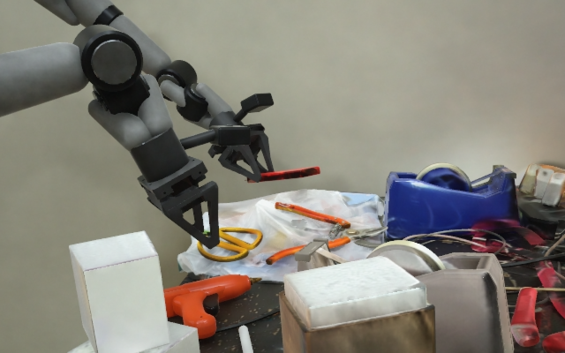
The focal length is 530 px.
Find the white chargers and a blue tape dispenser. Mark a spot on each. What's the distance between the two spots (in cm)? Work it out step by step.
White chargers: at (542, 182), depth ≈ 89.7 cm
Blue tape dispenser: at (425, 206), depth ≈ 84.1 cm
Gap across the image ≈ 21.7 cm
Depth gap = 89.7 - 84.1 = 5.6 cm
Straight-line distance = √(gap across the image² + depth gap²) = √(21.7² + 5.6²) = 22.4 cm
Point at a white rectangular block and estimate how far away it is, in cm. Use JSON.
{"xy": [120, 289], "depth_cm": 42.6}
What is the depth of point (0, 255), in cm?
131.5
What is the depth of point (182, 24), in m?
1.126
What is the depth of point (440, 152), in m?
1.103
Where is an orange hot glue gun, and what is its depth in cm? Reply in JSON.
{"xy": [190, 303], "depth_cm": 62.0}
